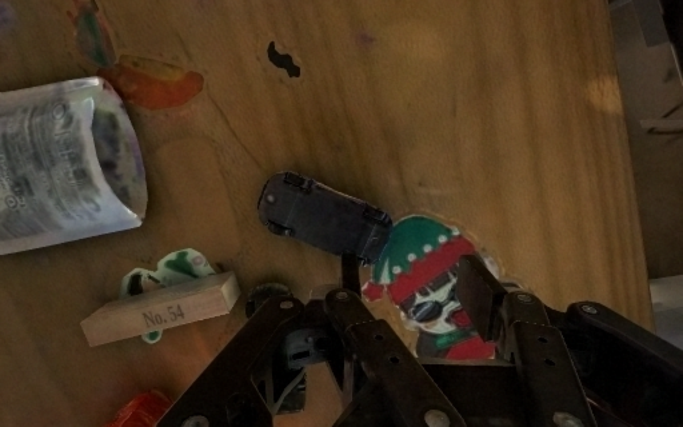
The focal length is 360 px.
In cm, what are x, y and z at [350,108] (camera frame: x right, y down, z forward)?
(0.5, -5.5, 19.0)

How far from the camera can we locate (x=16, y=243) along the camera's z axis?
19.4 cm

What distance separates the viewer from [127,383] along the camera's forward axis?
22.1cm

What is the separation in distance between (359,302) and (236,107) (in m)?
0.126

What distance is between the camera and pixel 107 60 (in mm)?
183

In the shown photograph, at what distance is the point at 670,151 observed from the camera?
3.716 feet

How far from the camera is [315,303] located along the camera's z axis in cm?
12.7

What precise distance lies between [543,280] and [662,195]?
1.322 meters

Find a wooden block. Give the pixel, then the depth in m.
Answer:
(132, 310), 0.184 m

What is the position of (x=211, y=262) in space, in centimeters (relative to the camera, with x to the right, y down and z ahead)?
(-7.4, 2.8, 20.6)

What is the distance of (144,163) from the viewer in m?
0.194

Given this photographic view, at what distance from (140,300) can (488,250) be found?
0.642 feet

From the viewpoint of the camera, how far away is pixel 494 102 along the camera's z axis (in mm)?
190

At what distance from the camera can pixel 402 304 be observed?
21.3 centimetres

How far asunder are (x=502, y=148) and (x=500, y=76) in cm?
3.7

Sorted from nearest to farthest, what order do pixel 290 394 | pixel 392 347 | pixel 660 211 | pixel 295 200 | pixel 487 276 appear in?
pixel 392 347 < pixel 487 276 < pixel 295 200 < pixel 290 394 < pixel 660 211

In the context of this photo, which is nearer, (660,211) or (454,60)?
(454,60)

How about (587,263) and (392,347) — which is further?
(587,263)
